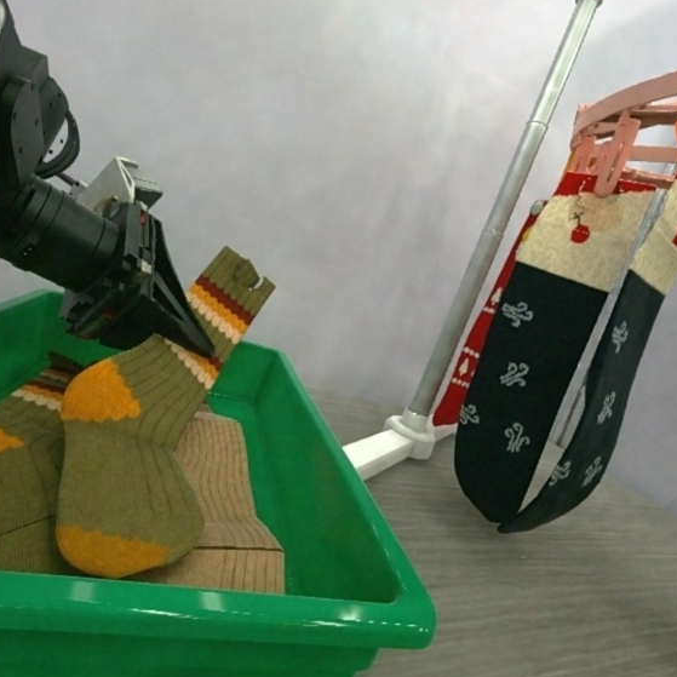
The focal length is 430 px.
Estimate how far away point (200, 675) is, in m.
0.140
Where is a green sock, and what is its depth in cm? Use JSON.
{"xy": [101, 494], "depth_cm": 20.1}
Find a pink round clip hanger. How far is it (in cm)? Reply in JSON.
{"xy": [608, 113], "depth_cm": 33.9}
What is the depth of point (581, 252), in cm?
33.3
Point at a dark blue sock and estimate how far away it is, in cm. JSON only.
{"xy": [543, 303], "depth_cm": 34.6}
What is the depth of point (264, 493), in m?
0.306
